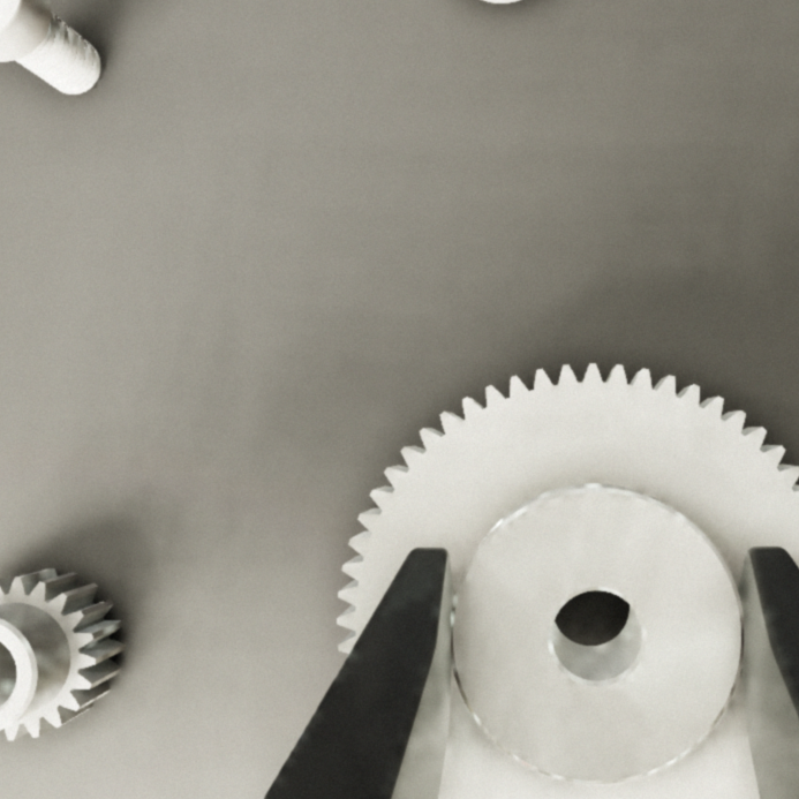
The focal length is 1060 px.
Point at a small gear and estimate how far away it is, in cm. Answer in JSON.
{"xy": [37, 648], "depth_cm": 13.7}
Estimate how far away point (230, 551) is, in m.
0.156
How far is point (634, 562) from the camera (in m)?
0.119
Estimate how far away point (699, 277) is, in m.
0.156
